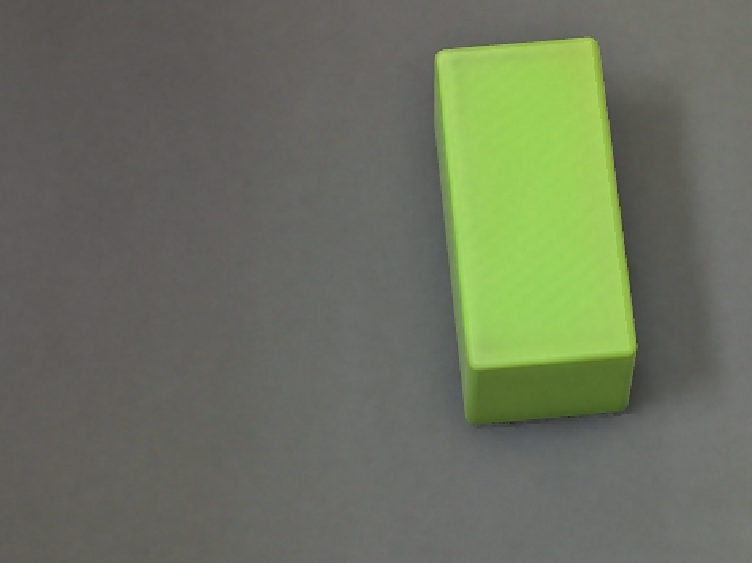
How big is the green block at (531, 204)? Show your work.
Physical span ≈ 6.8 cm
Edges: (515, 44), (554, 417)
Span in pixels = √((554 - 515)² + (417 - 44)²) = 375 px
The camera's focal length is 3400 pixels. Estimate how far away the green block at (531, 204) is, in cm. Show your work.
Depth = focal length · physical span / span in pixels = 3400 · 6.8 / 375 = 61.7 cm
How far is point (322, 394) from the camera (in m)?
0.62
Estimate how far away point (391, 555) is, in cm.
61.3
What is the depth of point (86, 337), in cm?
62.7
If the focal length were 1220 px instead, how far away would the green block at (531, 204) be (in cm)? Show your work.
Depth = focal length · physical span / span in pixels = 1220 · 6.8 / 375 = 22.1 cm
